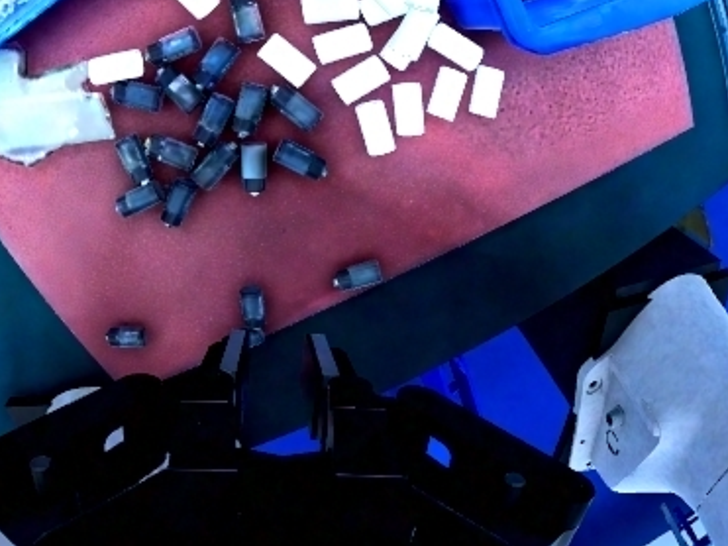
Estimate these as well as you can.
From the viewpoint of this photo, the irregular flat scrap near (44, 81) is 16.0 cm away.
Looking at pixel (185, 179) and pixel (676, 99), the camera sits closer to pixel (185, 179).
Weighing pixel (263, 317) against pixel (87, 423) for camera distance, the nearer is pixel (87, 423).
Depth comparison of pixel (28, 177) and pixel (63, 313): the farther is pixel (63, 313).
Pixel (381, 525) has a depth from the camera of 5.6 cm.
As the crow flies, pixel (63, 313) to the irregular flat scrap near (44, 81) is 14.4 cm.
